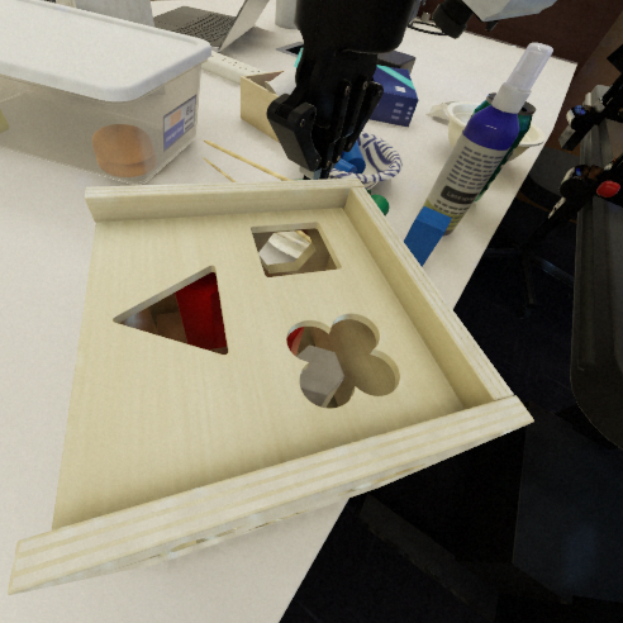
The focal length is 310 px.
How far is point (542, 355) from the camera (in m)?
1.232
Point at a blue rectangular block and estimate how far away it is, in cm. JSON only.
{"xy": [424, 236], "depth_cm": 29.7}
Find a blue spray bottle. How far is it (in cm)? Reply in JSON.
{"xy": [479, 142], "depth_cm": 29.7}
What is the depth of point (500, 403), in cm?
9.4
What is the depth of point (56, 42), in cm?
31.8
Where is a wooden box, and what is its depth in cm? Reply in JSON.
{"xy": [112, 541], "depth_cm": 6.3}
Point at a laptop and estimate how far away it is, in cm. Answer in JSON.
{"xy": [182, 22], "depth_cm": 80.6}
